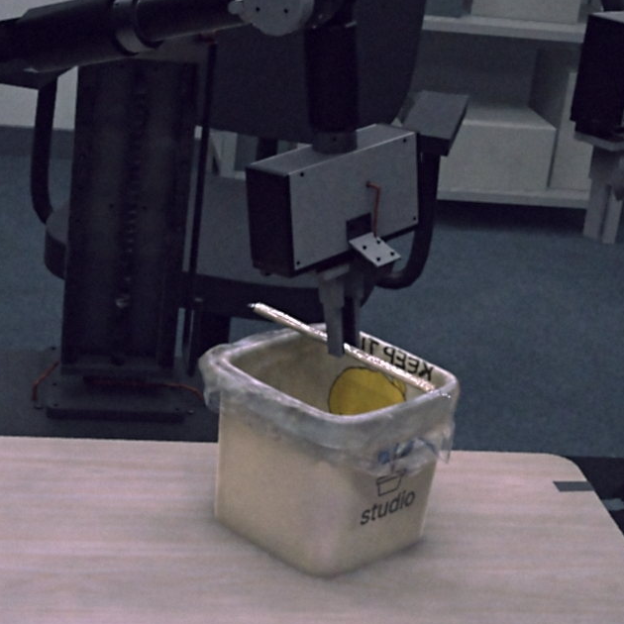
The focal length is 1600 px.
[request] Roughly how far is the spot at <614, 140> from the spot at <330, 609> in the actual scene? Tell me briefly.
[reply] approx 0.43 m
[request] What depth does the camera see the spot at <614, 140> at? Tell me briefly.
[reply] 1.22 m, roughly.
[request] Give me the direct distance from the spot at <474, 445> to the spot at <92, 308>. Tell me briefly.
[reply] Close to 1.11 m.
[request] Which object, the spot at <474, 445> or the spot at <23, 464>, has more distance to the camera? Tell me briefly.
[reply] I'd go with the spot at <474, 445>.
[request] Please report the distance between the lens and the spot at <92, 308>. Tell me briefly.
[reply] The camera is 1.97 m from the spot at <92, 308>.
[request] what is distance of the spot at <34, 31> to the camera
Tell me briefly.
[reply] Close to 1.29 m.
